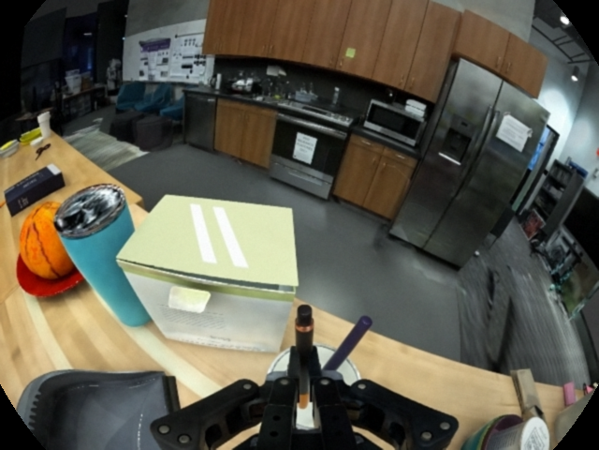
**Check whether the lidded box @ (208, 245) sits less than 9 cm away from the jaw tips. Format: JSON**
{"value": false}

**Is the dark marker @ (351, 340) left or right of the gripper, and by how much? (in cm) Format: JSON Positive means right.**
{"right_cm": 3.6}

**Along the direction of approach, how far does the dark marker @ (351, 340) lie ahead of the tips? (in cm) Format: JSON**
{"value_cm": 1.4}

